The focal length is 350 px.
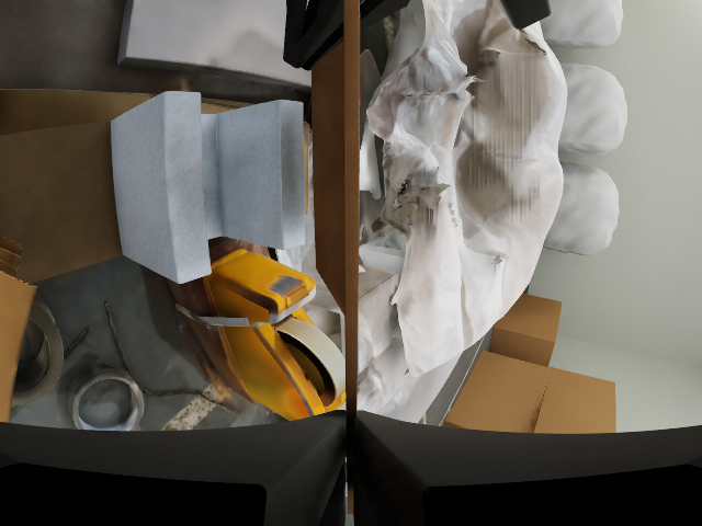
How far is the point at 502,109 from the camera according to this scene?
0.538 meters

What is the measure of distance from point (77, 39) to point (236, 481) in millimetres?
396

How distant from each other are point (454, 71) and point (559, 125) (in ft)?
0.994

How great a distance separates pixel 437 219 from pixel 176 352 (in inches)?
16.79

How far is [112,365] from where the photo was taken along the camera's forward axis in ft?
1.019

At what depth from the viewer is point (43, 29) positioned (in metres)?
0.177

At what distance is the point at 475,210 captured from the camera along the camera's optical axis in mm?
684

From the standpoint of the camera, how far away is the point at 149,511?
2.3 cm

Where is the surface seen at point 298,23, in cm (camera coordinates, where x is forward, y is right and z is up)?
(17.2, -3.1, 14.3)

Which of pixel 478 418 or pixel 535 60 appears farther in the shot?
pixel 478 418

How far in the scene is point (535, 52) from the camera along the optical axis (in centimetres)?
47.2

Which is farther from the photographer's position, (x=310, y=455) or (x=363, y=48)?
(x=363, y=48)

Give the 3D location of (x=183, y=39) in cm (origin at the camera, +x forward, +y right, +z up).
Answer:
(28.3, -17.6, 23.5)

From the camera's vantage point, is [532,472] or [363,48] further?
[363,48]

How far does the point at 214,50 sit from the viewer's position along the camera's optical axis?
1.039 ft

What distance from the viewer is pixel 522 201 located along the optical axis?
2.080 feet

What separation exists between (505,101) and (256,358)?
22.43 inches
